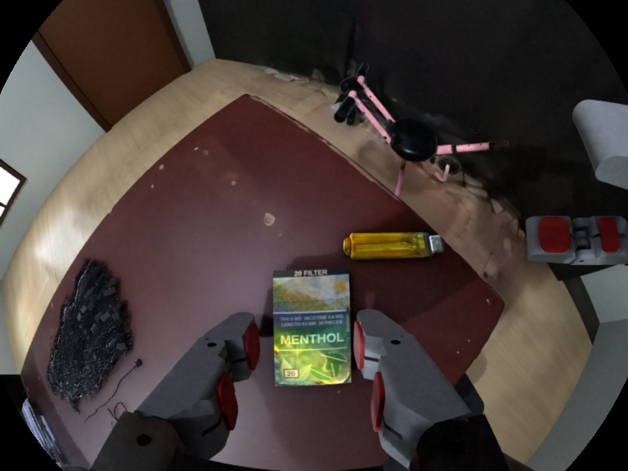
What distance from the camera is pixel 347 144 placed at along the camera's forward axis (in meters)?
1.207

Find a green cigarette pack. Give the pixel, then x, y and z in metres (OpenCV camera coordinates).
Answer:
(300, 342), at (-0.011, 0.083, 0.172)

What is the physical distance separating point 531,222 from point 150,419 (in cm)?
27.2

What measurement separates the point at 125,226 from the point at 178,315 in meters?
0.141

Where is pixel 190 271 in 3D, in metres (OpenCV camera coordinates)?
(-0.124, 0.037, 0.215)

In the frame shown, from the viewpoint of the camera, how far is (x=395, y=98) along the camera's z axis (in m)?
0.984

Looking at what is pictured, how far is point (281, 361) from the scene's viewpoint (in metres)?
0.167

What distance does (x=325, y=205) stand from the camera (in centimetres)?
23.6

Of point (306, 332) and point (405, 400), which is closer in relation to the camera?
point (405, 400)

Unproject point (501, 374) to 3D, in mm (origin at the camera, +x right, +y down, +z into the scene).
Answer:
(958, 712, 792)

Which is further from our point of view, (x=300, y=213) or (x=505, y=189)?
(x=505, y=189)

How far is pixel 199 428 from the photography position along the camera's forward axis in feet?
0.223

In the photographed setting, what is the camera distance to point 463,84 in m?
0.674

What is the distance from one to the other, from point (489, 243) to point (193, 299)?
4.347ft

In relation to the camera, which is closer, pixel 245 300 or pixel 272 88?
pixel 245 300

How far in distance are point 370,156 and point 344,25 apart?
29.85 inches

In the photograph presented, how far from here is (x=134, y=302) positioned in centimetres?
20.3

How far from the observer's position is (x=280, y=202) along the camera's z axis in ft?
0.779

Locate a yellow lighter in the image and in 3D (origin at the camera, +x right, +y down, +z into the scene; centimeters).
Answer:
(406, 242), at (8.7, 0.6, 21.0)
